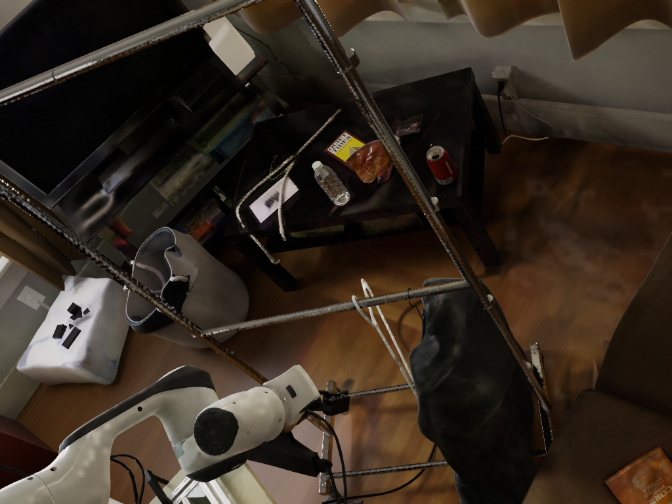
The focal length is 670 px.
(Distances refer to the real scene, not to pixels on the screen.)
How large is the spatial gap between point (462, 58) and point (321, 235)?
84.0 cm

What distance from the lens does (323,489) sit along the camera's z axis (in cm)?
213.4

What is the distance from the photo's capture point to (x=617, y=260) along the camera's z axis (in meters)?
2.184

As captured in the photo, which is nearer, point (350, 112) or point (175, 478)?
point (175, 478)

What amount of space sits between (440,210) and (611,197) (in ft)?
1.909

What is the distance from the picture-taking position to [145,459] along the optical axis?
105.18 inches

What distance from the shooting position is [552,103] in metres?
2.437

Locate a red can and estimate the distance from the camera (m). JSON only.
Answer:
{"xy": [447, 175], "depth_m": 2.072}

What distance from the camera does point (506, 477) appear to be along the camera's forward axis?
5.352 ft

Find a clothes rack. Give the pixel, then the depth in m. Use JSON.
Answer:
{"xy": [310, 9], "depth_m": 0.865}

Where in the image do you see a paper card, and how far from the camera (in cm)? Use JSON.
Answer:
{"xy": [263, 210], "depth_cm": 243.4}

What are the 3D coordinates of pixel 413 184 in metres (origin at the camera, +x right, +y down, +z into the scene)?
(0.130, -0.114, 1.136)

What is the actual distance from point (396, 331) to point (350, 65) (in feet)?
5.245

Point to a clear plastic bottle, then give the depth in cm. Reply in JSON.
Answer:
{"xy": [327, 184], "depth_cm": 217.5}

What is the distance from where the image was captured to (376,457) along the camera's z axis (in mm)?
2220

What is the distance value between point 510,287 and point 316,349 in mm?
757

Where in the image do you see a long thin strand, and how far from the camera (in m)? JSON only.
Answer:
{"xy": [305, 145], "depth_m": 2.509}

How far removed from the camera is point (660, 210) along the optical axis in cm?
220.3

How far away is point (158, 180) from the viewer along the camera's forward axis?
9.725 feet

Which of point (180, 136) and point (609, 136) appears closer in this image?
point (609, 136)

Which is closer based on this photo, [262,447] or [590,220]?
[262,447]

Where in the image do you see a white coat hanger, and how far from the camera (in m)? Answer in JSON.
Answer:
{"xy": [403, 370], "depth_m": 1.536}

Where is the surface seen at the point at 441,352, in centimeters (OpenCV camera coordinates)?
(23.1, 22.0, 147.0)
